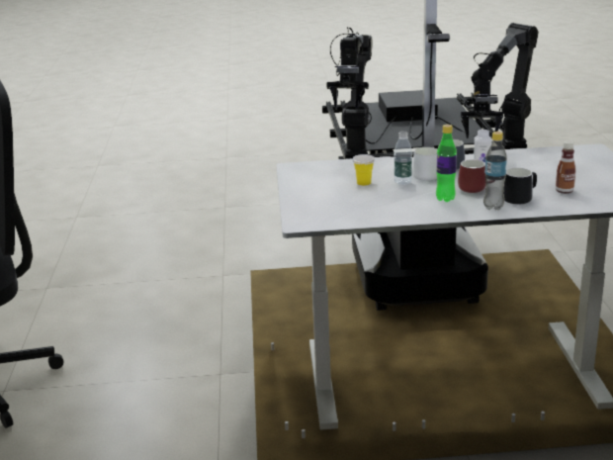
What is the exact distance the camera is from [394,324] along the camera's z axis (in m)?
3.512

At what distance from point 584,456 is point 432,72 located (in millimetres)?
1461

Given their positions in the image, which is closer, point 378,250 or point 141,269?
point 378,250

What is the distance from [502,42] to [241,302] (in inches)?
60.60

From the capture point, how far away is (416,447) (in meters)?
2.812

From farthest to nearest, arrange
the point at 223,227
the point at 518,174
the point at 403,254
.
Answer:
the point at 223,227 > the point at 403,254 > the point at 518,174

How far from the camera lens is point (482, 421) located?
291.9 centimetres

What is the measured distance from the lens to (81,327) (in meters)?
3.597

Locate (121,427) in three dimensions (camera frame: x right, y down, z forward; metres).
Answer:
(-0.638, 0.681, 2.974)

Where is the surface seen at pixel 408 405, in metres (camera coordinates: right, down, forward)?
(0.358, 0.613, 3.021)

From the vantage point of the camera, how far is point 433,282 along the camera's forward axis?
138.06 inches

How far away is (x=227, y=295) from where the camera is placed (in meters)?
3.799

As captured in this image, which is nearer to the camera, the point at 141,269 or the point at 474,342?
the point at 474,342

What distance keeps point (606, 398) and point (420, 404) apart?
636 millimetres

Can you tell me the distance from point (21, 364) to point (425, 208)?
173.0cm

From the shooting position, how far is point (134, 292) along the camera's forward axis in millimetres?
3860

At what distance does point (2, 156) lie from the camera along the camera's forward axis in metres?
2.762
